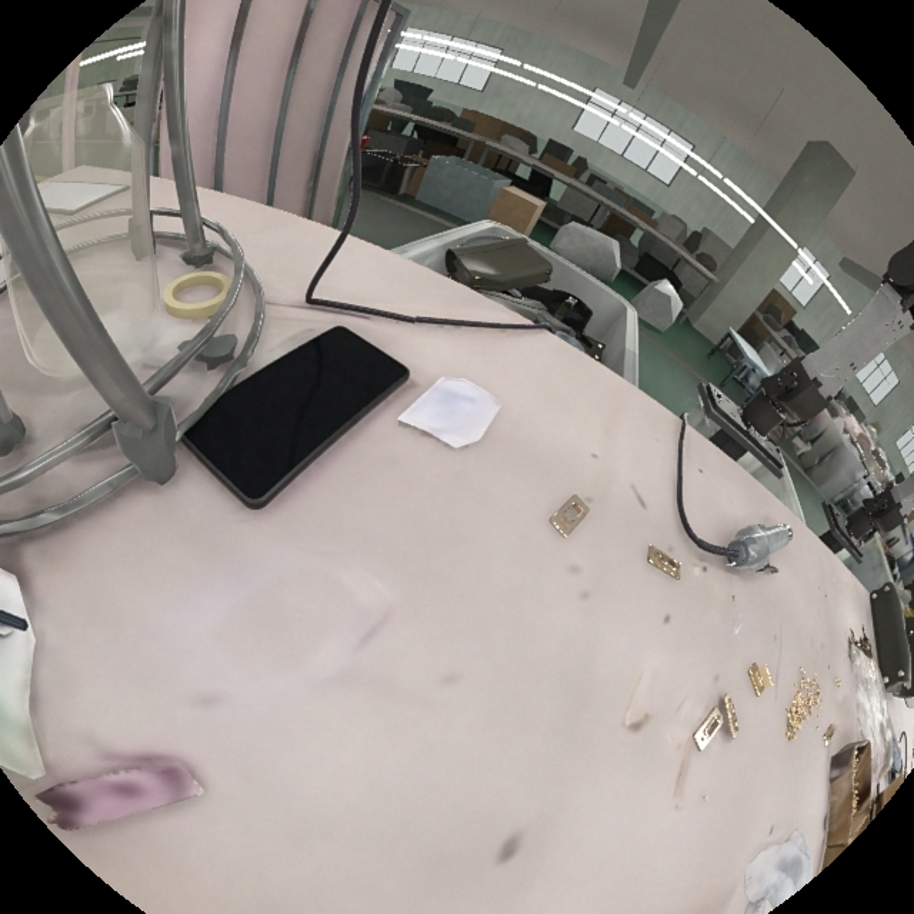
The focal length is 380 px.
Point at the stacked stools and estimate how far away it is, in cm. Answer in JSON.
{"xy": [74, 322], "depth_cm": 8.2}
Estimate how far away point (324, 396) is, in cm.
23.3
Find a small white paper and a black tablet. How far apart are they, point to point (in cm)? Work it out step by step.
Small white paper: pixel (444, 414), depth ~ 26.9 cm
Black tablet: pixel (330, 370), depth ~ 24.8 cm
Gap in the image plane ~ 8.4 cm
Depth gap = 26.9 - 24.8 = 2.1 cm
Distance = sqrt(gap in the image plane**2 + depth gap**2) = sqrt(8.4**2 + 2.1**2) = 8.7 cm
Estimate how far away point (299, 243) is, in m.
0.360
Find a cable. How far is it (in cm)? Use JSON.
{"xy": [362, 80], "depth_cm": 14.4}
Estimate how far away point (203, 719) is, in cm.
11.2
